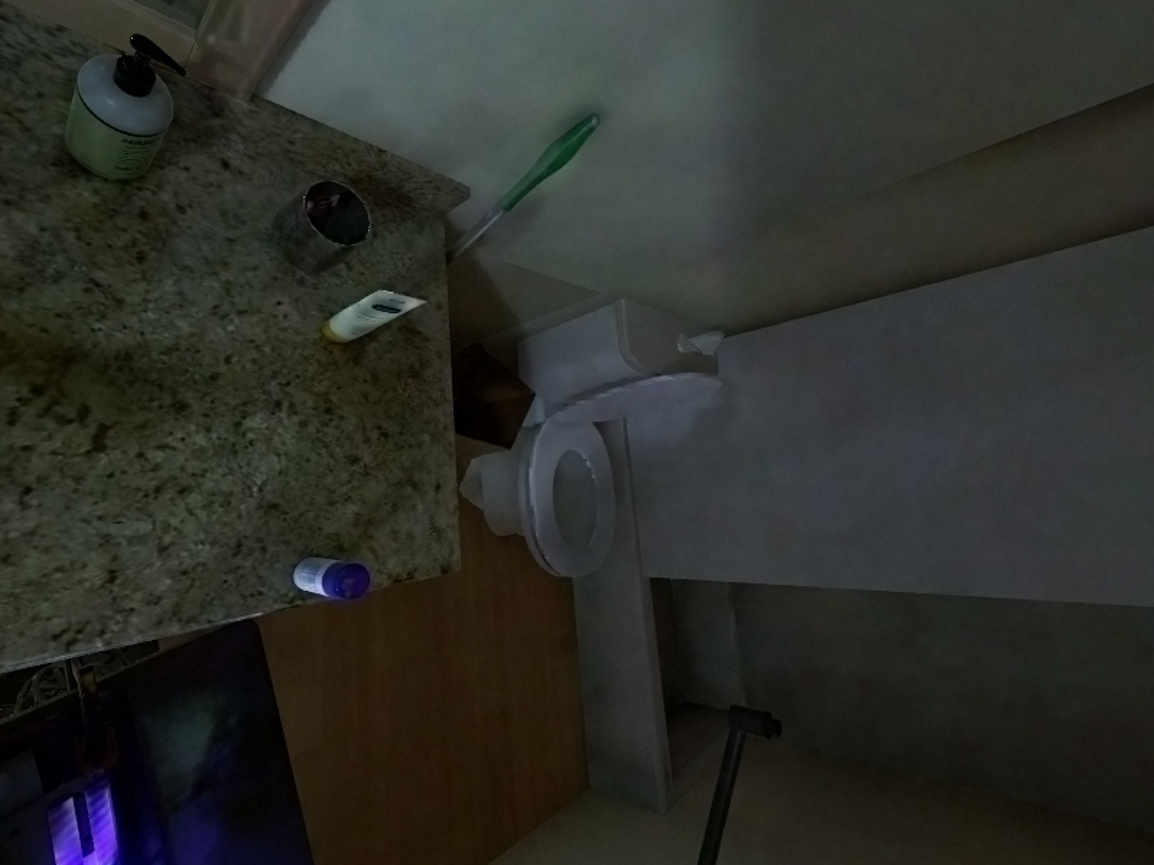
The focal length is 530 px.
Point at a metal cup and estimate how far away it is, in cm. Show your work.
Location: (348, 210)
Edge pixels: (284, 262), (355, 192)
Size in the image = √((355 - 284)² + (262 - 192)²) = 100 px
True size ≈ 12.0 cm
Distance from the camera = focal length × true size / size in the image = 530 × 12.0 / 100 = 63.6 cm
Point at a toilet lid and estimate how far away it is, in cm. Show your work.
Location: (644, 390)
Edge pixels: (556, 418), (720, 377)
Size in the image = √((720 - 556)² + (418 - 377)²) = 169 px
True size ≈ 49.4 cm
Distance from the camera = focal length × true size / size in the image = 530 × 49.4 / 169 = 154.9 cm
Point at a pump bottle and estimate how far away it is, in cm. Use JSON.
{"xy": [136, 98], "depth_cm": 46.6}
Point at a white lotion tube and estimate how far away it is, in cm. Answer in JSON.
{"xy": [369, 306], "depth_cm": 60.4}
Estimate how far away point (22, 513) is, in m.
0.456
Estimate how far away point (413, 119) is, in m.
0.659
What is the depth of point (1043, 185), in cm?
97.8
